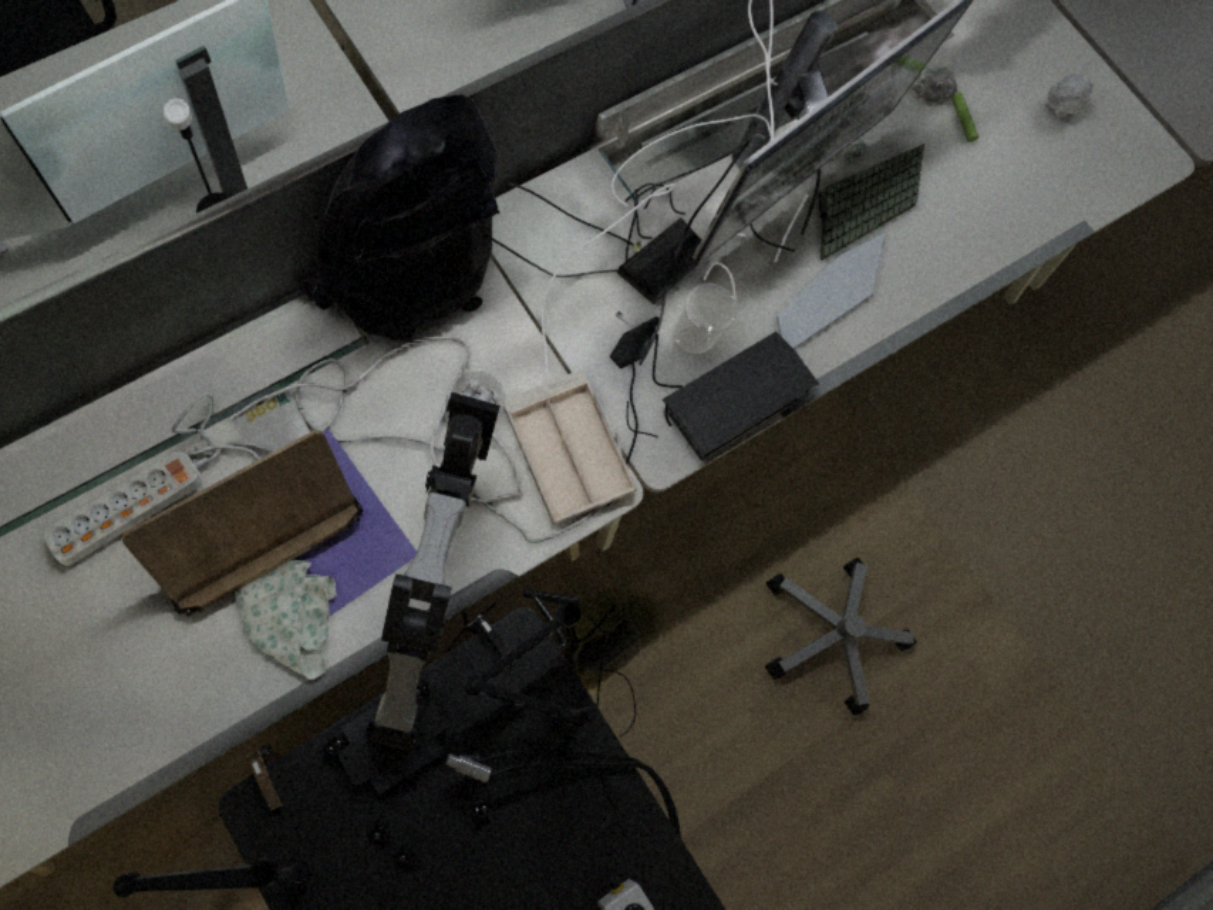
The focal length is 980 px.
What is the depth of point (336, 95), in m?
2.270
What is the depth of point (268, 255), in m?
1.929
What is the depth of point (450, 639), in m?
2.635
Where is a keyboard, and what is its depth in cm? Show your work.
Position in the image: (865, 196)
Edges: (855, 173), (884, 223)
Apparent size = sqrt((884 - 855)**2 + (223 - 173)**2) = 58 px
Real size ~ 13.6 cm
Distance from the camera = focal length * real size / apparent size = 980 * 13.6 / 58 = 229.8 cm
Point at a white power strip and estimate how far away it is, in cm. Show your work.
Position in the image: (148, 485)
Edges: (51, 551), (206, 458)
Apparent size = sqrt((206 - 51)**2 + (551 - 458)**2) = 181 px
Real size ~ 34.0 cm
Distance from the camera = focal length * real size / apparent size = 980 * 34.0 / 181 = 184.1 cm
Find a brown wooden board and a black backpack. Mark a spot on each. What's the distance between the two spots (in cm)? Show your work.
Brown wooden board: at (215, 543), depth ~ 183.1 cm
Black backpack: at (417, 250), depth ~ 182.9 cm
Difference in the image plane ~ 66.5 cm
Depth difference = 183.1 - 182.9 = 0.2 cm
Total distance = sqrt(difference in the image plane**2 + depth difference**2) = sqrt(66.5**2 + 0.2**2) = 66.5 cm
